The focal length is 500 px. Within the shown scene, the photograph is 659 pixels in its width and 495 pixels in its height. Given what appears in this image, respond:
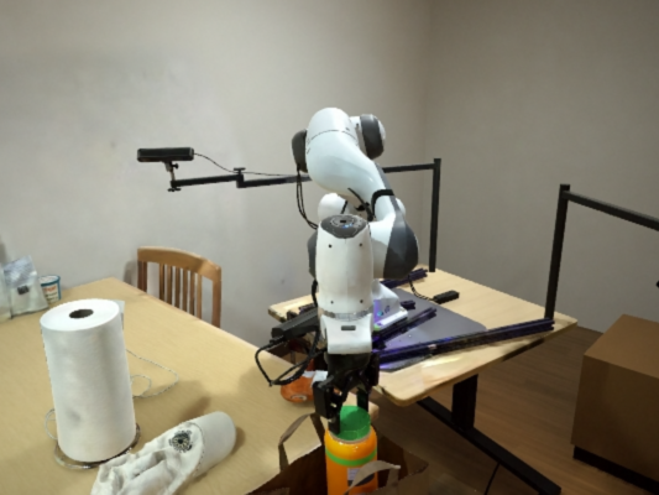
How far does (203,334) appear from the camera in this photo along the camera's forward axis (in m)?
1.468

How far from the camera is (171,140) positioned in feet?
6.843

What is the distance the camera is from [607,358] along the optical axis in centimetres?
189.9

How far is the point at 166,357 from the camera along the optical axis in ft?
4.408

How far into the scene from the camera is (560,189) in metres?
1.525

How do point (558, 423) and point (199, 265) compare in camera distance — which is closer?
point (199, 265)

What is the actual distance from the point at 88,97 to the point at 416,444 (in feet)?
6.218

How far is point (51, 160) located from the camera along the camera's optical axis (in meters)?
1.734

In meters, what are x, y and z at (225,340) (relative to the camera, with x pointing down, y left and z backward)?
(0.268, 0.298, -1.430)

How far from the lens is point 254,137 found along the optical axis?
243.1cm

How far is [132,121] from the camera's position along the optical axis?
1.941m

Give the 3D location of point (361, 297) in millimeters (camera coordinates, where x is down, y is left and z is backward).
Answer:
(75, -47, -751)

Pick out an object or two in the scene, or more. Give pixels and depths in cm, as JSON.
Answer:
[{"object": "small white pouch", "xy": [21, 300], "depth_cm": 159.3}, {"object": "white cap", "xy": [186, 448], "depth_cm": 93.7}, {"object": "yogurt cup", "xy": [55, 288], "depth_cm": 169.7}, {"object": "green round lid", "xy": [350, 418], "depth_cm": 85.2}, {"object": "white paper towel roll", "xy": [87, 418], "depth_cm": 91.1}]

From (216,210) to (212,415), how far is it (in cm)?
145.3

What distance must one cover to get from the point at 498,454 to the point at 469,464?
0.142 m

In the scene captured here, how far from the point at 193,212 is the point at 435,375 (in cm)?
136.2

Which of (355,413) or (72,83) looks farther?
(72,83)

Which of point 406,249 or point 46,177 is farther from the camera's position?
point 46,177
